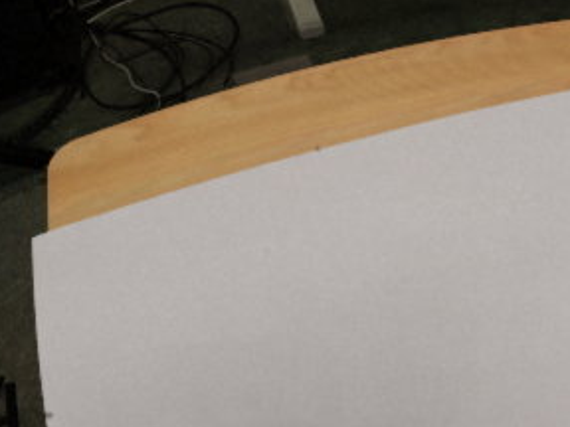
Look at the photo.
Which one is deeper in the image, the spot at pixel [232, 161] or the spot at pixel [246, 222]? Farther: the spot at pixel [232, 161]
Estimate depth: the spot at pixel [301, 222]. Roughly 0.364 m from the viewpoint.
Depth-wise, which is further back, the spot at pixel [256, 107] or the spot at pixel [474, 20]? Probably the spot at pixel [474, 20].
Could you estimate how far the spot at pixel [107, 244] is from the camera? I'd say 0.373 m.
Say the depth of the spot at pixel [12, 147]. Around 1.247 m.
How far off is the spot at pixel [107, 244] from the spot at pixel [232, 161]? Approximately 0.107 m.
